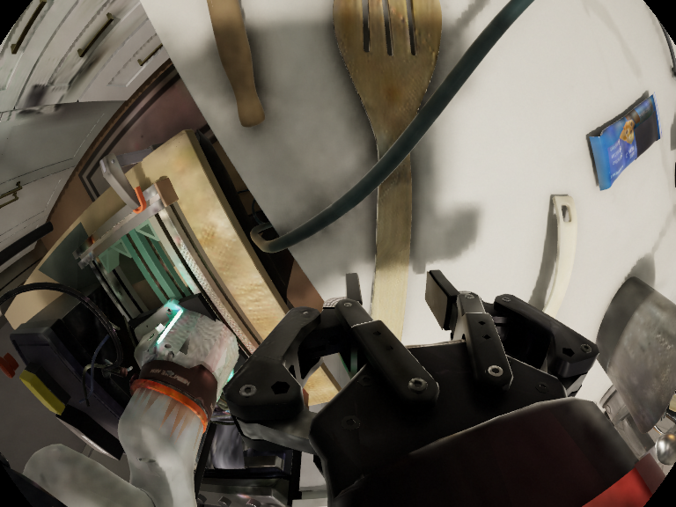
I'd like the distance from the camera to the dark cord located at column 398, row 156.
0.115 metres
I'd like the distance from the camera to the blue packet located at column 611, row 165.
0.135 metres
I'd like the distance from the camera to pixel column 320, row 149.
0.153 metres
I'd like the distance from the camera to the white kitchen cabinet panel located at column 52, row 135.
0.517 metres
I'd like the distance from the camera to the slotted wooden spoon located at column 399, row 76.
0.127 metres
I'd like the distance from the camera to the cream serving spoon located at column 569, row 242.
0.160 metres
